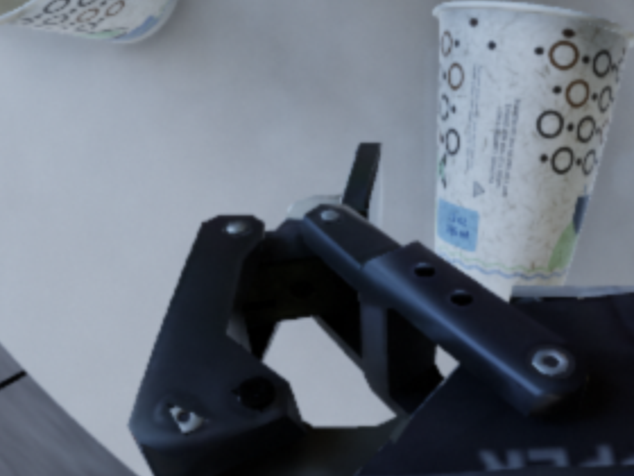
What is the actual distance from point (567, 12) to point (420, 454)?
0.523 ft

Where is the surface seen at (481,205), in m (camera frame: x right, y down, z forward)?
(0.062, -0.012, 0.205)

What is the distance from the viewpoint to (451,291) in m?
0.08

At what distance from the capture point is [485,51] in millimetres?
187

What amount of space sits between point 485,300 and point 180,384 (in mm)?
47

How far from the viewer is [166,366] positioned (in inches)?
3.18

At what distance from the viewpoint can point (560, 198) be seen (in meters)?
0.20

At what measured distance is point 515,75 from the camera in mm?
183

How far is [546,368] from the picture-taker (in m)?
0.07

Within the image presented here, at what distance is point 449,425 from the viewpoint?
73 millimetres

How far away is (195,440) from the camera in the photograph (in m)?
0.07

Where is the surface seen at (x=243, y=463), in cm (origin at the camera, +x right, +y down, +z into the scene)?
(-1.2, 3.2, 7.6)
